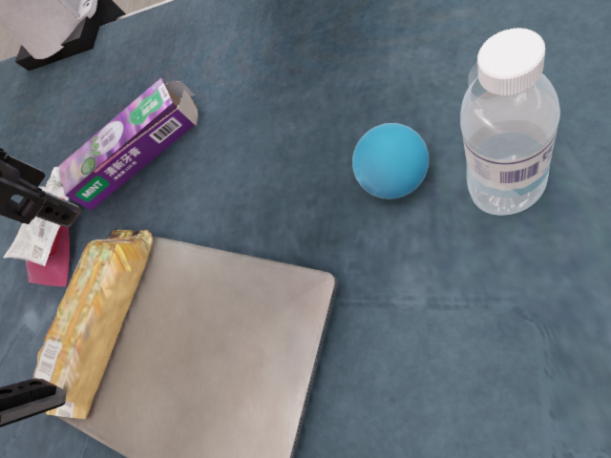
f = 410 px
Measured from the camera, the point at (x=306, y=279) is 37 centimetres away.
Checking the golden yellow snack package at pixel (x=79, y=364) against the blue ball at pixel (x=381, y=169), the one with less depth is the blue ball.
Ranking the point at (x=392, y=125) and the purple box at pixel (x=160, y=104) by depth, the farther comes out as the purple box at pixel (x=160, y=104).
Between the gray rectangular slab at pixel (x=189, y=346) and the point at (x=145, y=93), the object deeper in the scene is the point at (x=145, y=93).
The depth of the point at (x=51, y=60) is 73 centimetres.
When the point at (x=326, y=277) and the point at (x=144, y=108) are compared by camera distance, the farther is the point at (x=144, y=108).
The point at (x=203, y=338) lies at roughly 40 centimetres from the camera.
